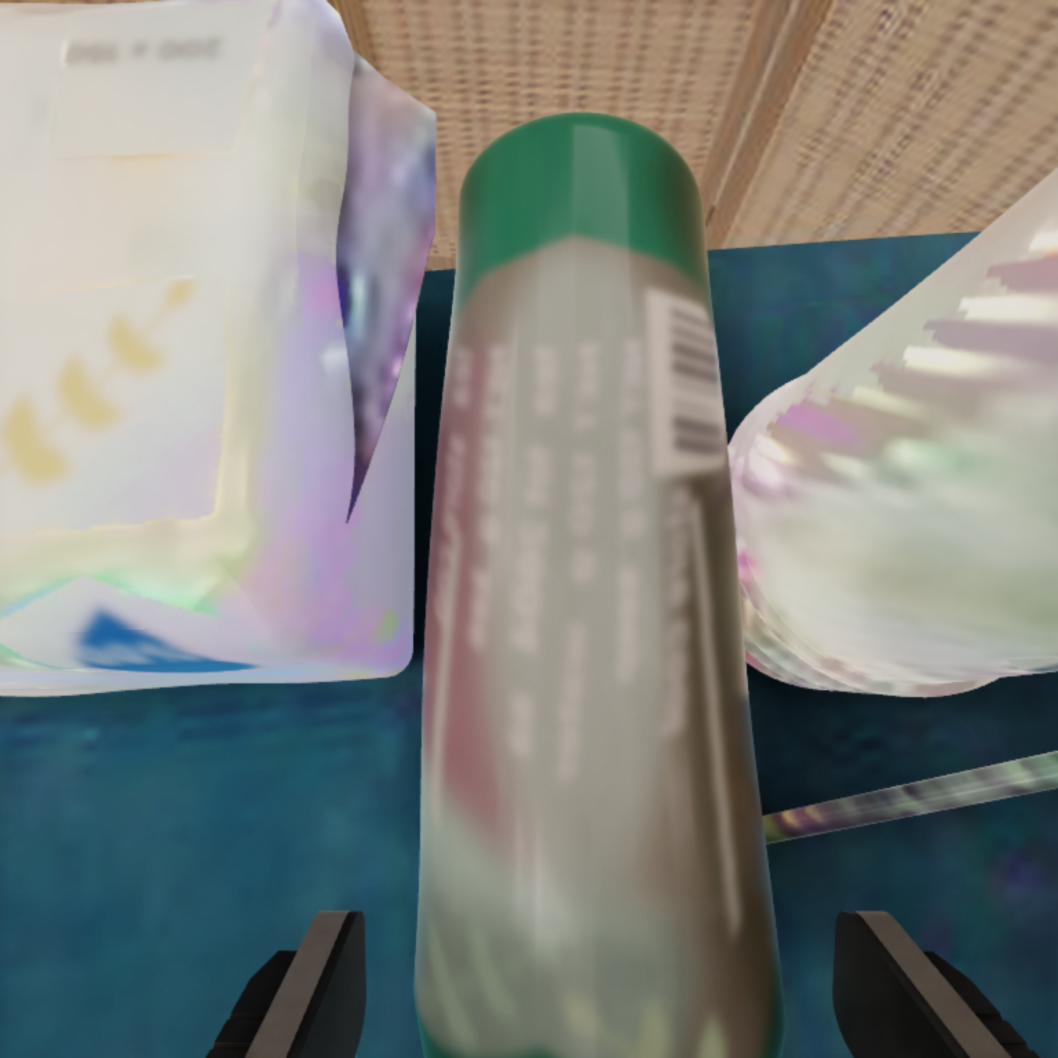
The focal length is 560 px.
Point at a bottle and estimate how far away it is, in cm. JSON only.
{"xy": [612, 719], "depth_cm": 8.1}
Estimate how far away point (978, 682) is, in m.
0.11
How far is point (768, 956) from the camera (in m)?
0.08
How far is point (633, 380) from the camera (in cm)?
9.6
